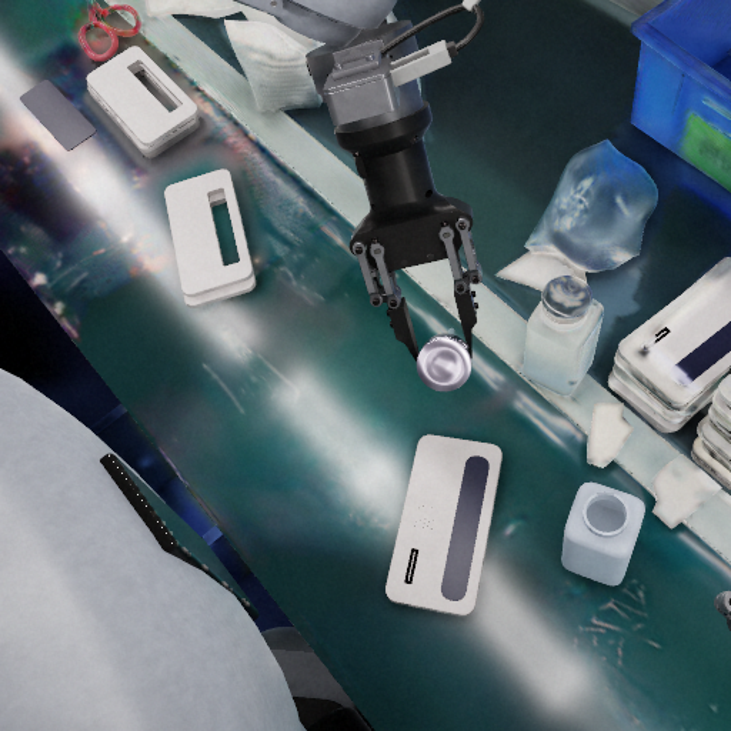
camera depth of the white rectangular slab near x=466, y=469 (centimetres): 83.0
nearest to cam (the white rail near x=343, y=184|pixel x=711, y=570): pixel x=711, y=570
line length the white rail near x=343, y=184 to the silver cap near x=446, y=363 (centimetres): 38.6
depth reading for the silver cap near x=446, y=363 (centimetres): 69.4
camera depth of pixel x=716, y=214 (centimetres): 93.4
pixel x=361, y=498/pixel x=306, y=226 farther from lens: pixel x=306, y=226
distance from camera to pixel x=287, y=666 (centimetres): 125.3
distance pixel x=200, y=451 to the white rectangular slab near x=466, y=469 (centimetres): 26.4
